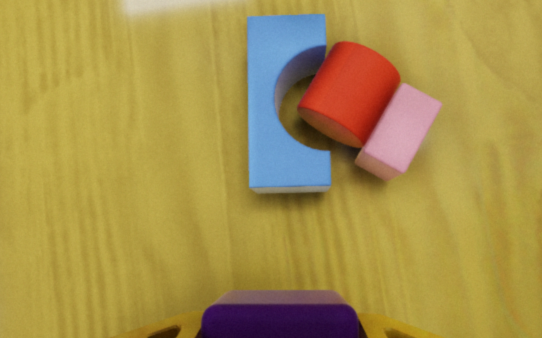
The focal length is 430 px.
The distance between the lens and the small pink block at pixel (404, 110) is 14.4 cm.
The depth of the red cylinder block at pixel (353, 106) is 14.6 cm.
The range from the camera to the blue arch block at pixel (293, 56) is 14.9 cm.
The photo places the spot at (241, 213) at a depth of 17.2 cm.
